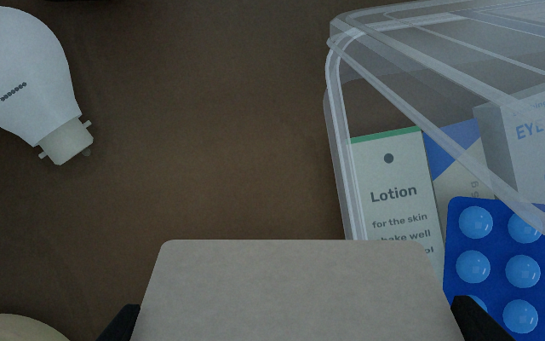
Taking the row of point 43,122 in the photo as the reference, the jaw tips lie below it.
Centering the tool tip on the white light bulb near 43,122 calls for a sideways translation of 4 inches left.
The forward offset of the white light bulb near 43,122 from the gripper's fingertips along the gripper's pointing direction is 4 inches.
